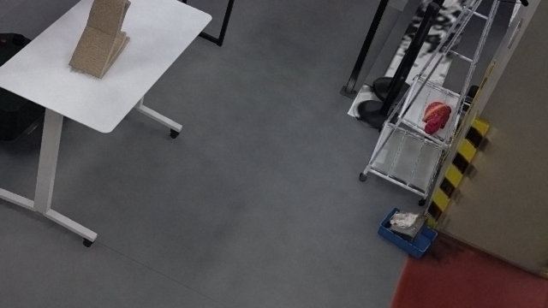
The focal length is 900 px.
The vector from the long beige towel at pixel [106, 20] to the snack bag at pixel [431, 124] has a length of 6.4 ft.
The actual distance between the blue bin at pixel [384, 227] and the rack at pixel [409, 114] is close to 2.2 ft.
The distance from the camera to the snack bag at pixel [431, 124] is 16.6 ft.
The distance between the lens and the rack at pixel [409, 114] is 17.1 ft.
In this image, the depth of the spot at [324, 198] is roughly 17.0 ft.
